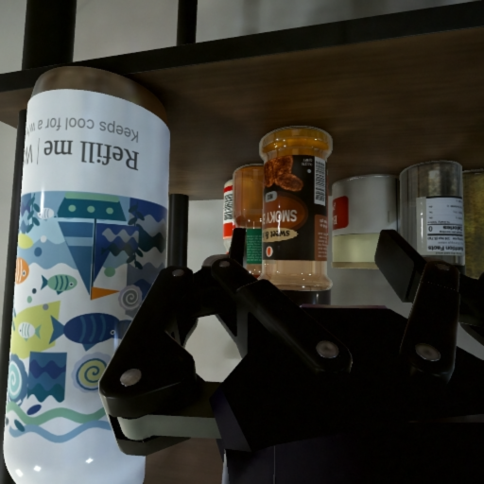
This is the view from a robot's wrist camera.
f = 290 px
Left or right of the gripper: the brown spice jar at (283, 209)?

left

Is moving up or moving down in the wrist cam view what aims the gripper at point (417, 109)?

up

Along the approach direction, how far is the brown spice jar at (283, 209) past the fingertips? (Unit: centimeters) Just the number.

4

